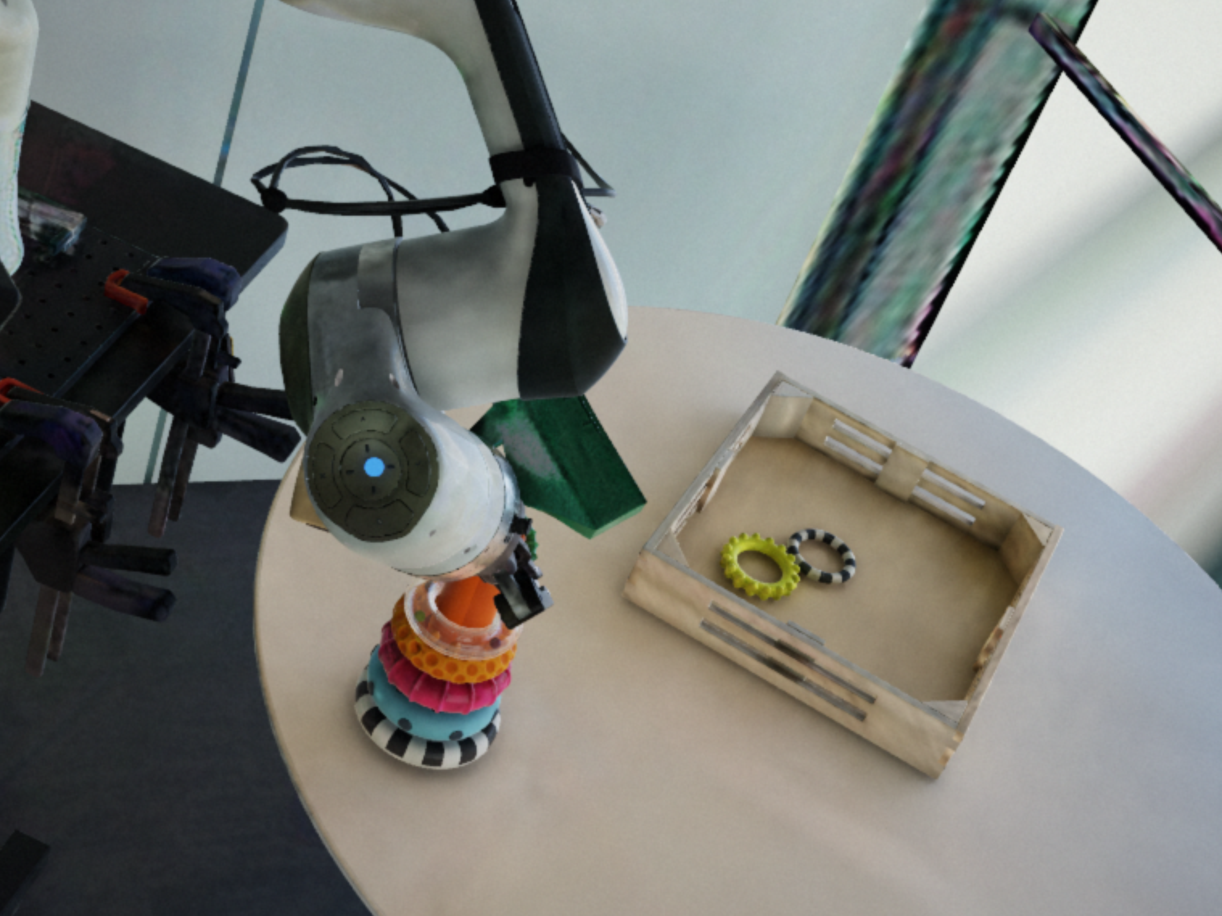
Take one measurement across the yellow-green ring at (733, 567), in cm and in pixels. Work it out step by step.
Real size ≈ 6.7 cm
Edge pixels: (723, 545), (796, 587)
Size in pixels = √((796 - 723)² + (587 - 545)²) = 84 px
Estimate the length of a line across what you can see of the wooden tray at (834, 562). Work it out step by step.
Real size ≈ 28.0 cm
Edge pixels: (690, 483), (1002, 655)
Size in pixels = √((1002 - 690)² + (655 - 483)²) = 356 px
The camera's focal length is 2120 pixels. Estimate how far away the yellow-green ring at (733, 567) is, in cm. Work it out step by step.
Depth = focal length · real size / size in pixels = 2120 · 6.7 / 84 = 169.1 cm
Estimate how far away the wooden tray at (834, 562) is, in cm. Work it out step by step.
Depth = focal length · real size / size in pixels = 2120 · 28.0 / 356 = 166.7 cm
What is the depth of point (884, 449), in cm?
191.9
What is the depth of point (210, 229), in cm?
185.1
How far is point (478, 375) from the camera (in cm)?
111.6
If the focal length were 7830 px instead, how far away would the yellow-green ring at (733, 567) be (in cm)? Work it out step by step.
Depth = focal length · real size / size in pixels = 7830 · 6.7 / 84 = 624.5 cm
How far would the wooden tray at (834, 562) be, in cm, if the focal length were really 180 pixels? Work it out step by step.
Depth = focal length · real size / size in pixels = 180 · 28.0 / 356 = 14.2 cm
